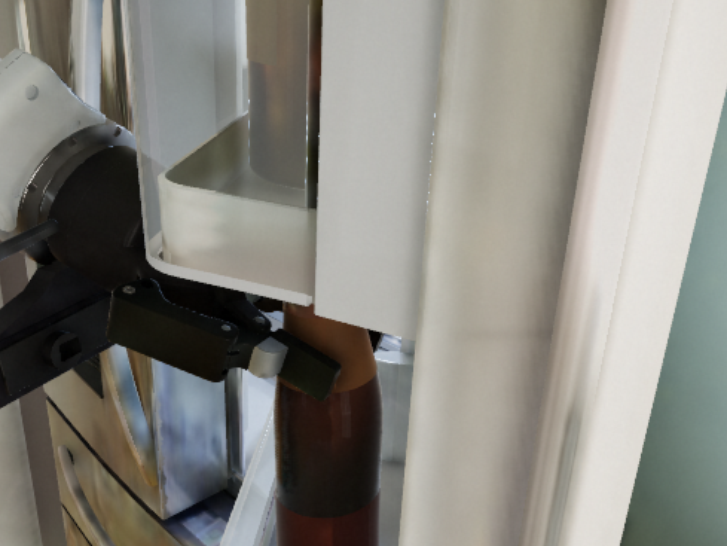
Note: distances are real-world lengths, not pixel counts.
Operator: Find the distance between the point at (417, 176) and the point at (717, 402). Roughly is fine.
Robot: I'd say 3 inches.
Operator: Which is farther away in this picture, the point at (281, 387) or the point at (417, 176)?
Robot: The point at (281, 387), it's more distant.
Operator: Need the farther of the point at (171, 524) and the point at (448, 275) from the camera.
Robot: The point at (171, 524).
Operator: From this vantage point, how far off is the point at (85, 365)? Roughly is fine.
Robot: The point at (85, 365) sits about 45 inches away.
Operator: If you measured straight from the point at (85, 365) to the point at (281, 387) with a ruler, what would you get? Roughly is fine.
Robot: Estimated: 35 inches.
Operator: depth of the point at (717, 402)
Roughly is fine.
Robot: Maybe 6 inches.
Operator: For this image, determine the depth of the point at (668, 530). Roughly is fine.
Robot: 6 inches, roughly.
